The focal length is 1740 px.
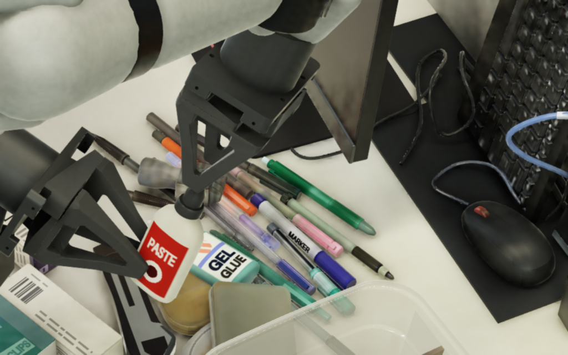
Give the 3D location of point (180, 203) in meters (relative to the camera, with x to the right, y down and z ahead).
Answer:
(-0.074, 0.019, 1.252)

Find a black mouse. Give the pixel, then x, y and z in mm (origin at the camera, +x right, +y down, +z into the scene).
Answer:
(535, 264), at (217, 75, 1503)

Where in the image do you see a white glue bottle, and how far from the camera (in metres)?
(162, 249), 1.272 metres

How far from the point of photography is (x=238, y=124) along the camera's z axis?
46.38 inches

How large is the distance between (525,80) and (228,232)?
29.2cm

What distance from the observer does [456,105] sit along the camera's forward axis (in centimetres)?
166.0

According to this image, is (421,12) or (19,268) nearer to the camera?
(19,268)

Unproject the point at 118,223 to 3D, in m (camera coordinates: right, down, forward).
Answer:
(-0.147, 0.041, 1.548)

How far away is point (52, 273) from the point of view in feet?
4.942

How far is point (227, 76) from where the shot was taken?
3.846ft

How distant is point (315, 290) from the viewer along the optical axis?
4.941 feet

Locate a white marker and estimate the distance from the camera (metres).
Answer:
(277,217), 1.545 metres

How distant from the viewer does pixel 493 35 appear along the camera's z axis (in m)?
1.566

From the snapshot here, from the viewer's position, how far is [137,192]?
5.117ft

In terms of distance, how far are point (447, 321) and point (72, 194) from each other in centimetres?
39.2

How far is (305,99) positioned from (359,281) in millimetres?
220

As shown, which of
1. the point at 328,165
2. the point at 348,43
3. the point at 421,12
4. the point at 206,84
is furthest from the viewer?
the point at 421,12

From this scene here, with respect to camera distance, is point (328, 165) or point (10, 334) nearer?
point (10, 334)

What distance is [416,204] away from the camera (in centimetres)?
157.5
